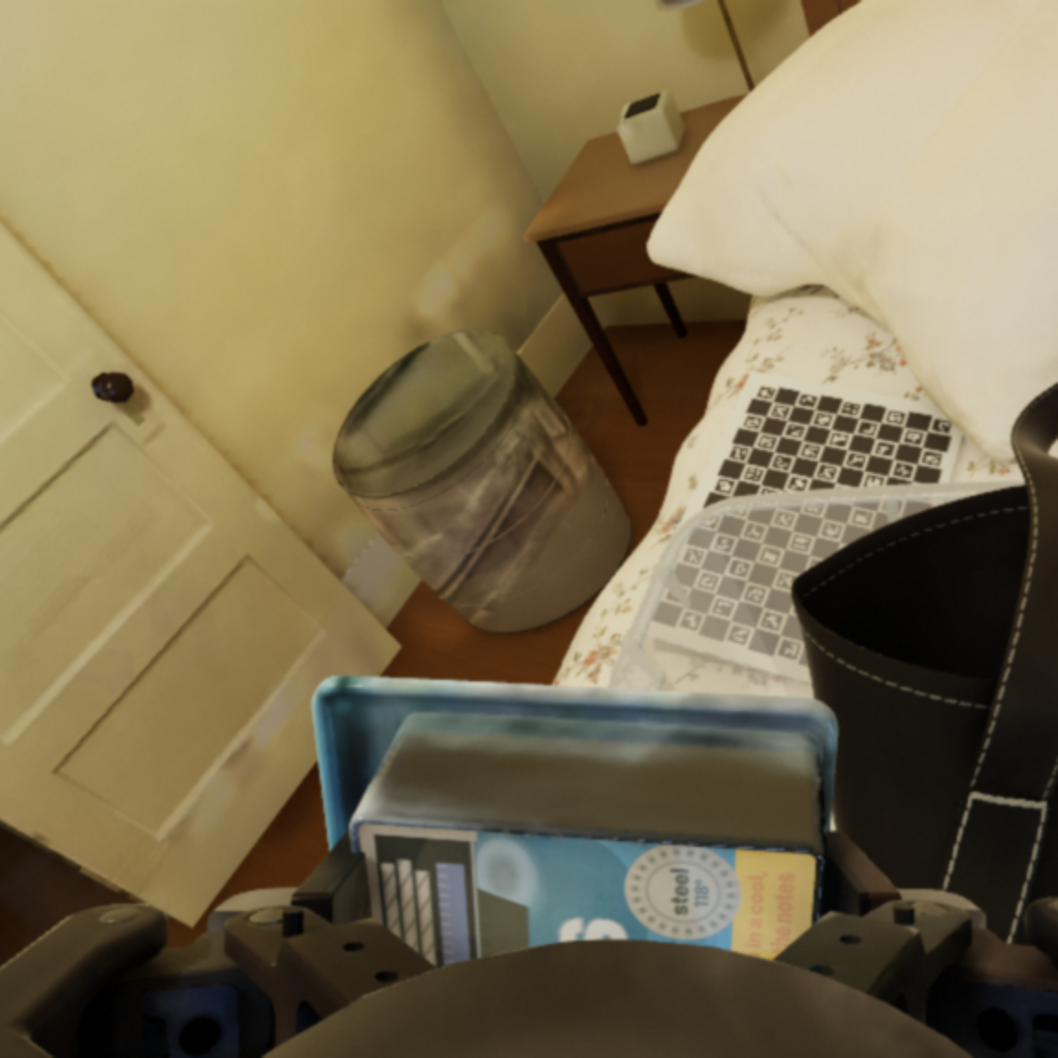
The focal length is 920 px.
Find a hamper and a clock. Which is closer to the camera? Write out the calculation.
Hamper: at (423, 471), depth ≈ 211.4 cm
Clock: at (641, 133), depth ≈ 191.4 cm
Depths: 191.4 < 211.4
Closer to the camera: clock
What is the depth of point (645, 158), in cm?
195.5
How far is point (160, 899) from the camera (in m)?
1.771
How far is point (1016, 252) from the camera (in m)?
0.709
